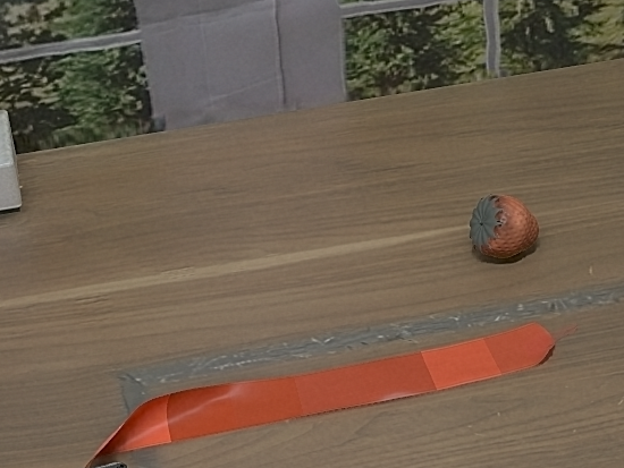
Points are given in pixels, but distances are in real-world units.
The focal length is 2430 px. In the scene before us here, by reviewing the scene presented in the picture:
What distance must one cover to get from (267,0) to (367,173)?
0.496ft

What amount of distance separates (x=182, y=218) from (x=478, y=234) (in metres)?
0.23

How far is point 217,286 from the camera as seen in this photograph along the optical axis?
1752mm

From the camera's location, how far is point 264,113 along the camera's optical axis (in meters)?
1.92

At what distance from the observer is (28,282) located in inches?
69.68

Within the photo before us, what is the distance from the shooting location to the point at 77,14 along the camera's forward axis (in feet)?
5.97

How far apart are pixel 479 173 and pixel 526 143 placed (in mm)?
51

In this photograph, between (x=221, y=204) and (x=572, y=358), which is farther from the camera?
(x=221, y=204)

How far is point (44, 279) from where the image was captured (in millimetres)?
1771

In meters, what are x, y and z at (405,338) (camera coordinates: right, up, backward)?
(0.065, -0.073, -1.696)

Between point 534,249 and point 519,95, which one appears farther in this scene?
point 519,95

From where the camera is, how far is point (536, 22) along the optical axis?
6.192ft

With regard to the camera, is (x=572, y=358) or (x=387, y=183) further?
(x=387, y=183)

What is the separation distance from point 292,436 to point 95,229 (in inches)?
10.68

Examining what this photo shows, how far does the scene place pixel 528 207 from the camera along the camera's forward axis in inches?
70.59

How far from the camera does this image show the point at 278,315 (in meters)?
1.72

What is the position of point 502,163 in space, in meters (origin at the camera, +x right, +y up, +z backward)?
(0.143, 0.053, -1.834)
